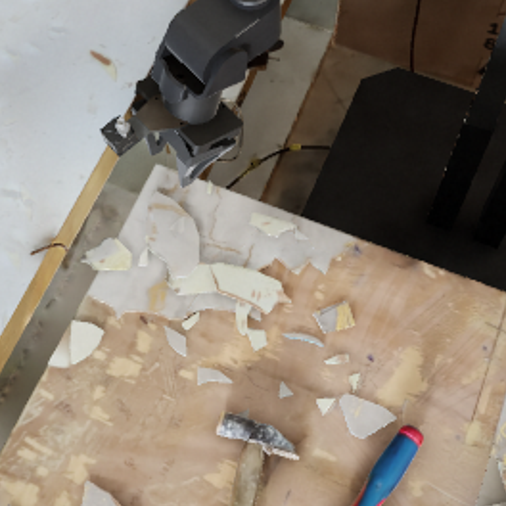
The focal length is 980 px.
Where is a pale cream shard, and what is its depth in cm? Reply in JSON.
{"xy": [102, 259], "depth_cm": 111.7}
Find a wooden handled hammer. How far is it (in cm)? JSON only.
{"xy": [255, 434], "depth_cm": 99.5}
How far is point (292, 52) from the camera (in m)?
2.389
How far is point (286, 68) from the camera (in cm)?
236.5
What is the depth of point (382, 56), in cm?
244.2
